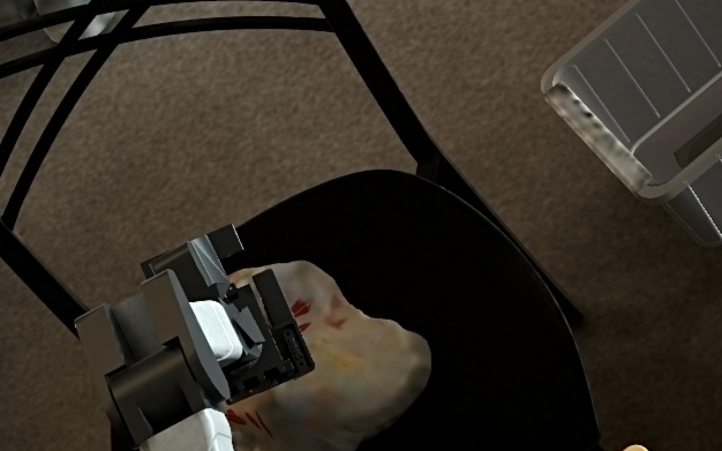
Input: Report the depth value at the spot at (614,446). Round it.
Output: 16 feet
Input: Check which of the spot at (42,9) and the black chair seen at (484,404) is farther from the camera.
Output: The spot at (42,9)
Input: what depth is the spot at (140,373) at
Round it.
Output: 12 feet
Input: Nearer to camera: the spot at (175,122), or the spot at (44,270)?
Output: The spot at (44,270)
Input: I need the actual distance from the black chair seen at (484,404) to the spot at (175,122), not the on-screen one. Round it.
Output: 4 feet
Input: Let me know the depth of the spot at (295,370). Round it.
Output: 14 feet
